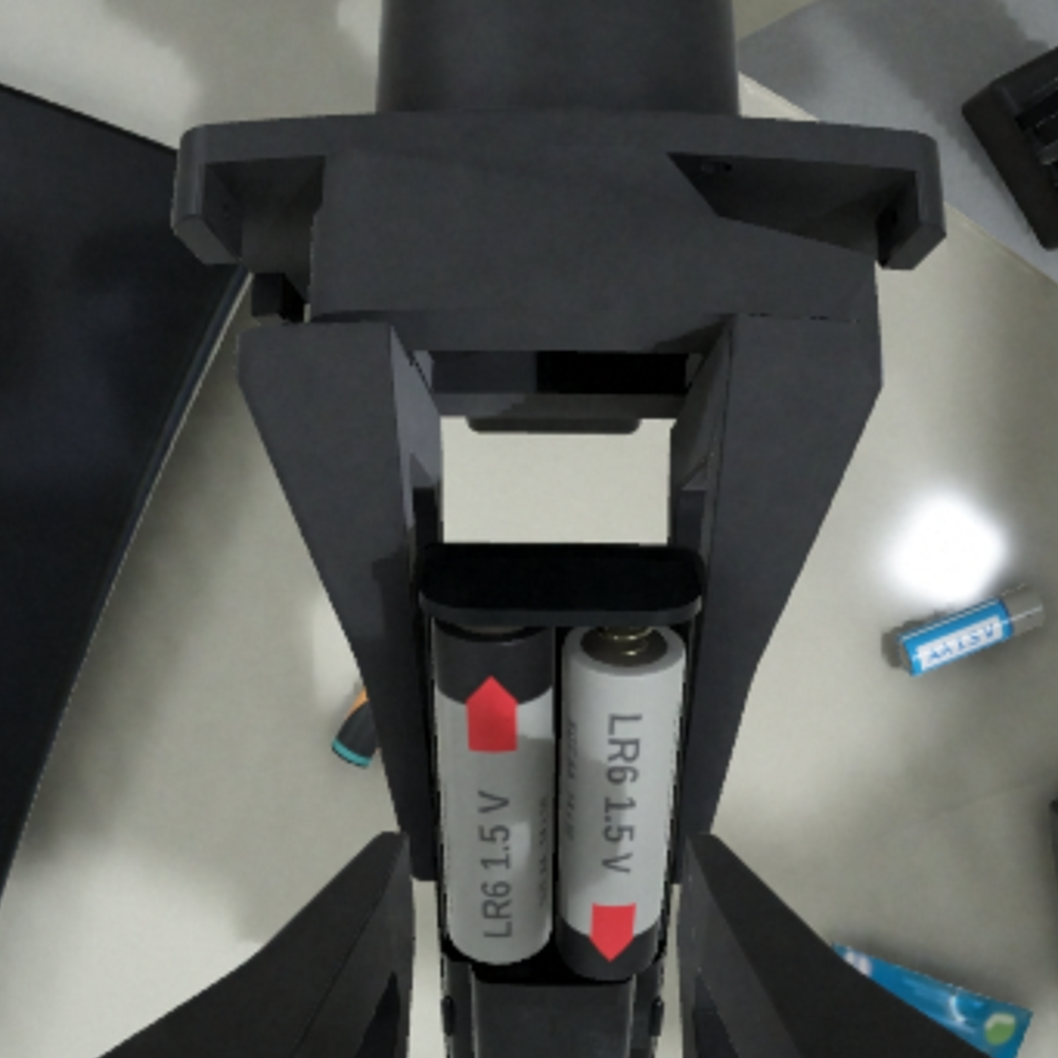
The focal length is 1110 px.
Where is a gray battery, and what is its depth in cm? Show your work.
Location: (597, 705)
Opposite edges: (559, 801), (673, 804)
Apparent span = sqrt((673 - 559)^2 + (804 - 801)^2) = 114 px
Real span ≈ 1.4 cm
Depth = focal length * real span / apparent span = 1110 * 1.4 / 114 = 13.6 cm
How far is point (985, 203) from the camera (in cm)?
89.4
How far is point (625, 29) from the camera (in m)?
0.133
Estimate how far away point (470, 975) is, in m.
0.152
